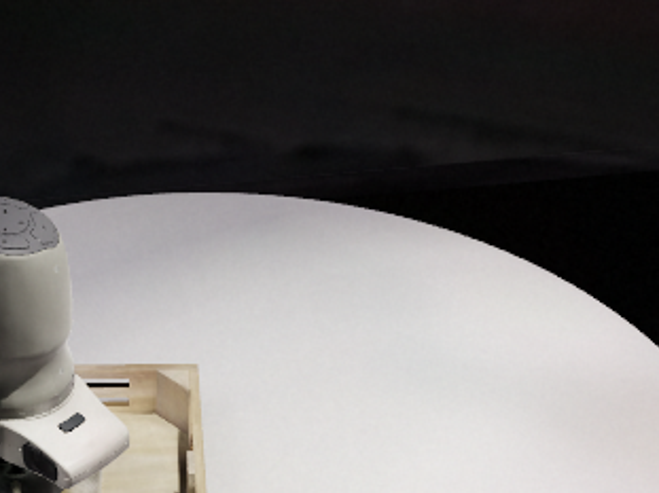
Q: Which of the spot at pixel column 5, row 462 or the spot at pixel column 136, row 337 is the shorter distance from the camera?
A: The spot at pixel column 5, row 462
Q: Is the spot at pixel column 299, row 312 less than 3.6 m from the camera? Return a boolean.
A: True
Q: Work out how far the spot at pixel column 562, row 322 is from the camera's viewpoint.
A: 2.09 m
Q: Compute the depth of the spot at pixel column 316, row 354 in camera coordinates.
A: 2.02 m
